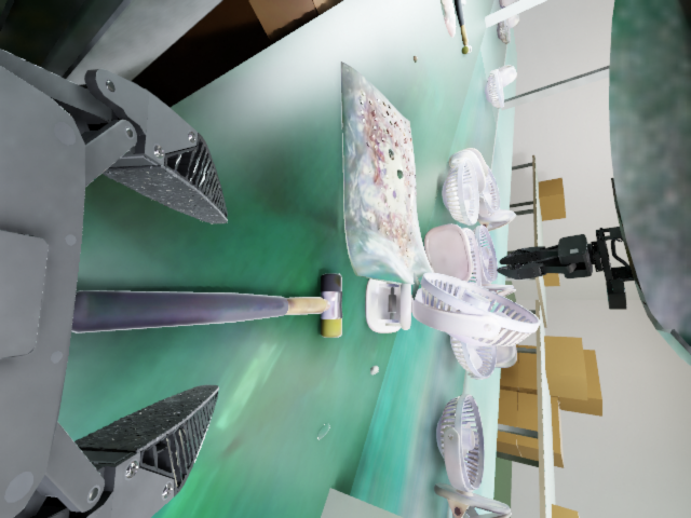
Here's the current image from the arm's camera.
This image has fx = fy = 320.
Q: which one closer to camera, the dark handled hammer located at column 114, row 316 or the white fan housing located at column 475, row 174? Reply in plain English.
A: Weighing the dark handled hammer located at column 114, row 316 against the white fan housing located at column 475, row 174 for camera distance, the nearer is the dark handled hammer.
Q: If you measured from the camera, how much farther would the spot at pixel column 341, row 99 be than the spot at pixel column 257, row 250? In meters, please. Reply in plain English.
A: How much farther the spot at pixel column 341, row 99 is than the spot at pixel column 257, row 250 from the camera: 0.125 m.
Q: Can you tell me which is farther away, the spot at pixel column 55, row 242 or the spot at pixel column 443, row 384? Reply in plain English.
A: Comparing the spot at pixel column 443, row 384 and the spot at pixel column 55, row 242, the more distant object is the spot at pixel column 443, row 384.
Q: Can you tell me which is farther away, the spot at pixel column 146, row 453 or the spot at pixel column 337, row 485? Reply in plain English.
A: Between the spot at pixel column 146, row 453 and the spot at pixel column 337, row 485, the more distant from the lens is the spot at pixel column 337, row 485.
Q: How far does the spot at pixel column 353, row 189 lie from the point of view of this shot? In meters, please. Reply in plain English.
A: From the lens, the spot at pixel column 353, row 189 is about 0.397 m away.
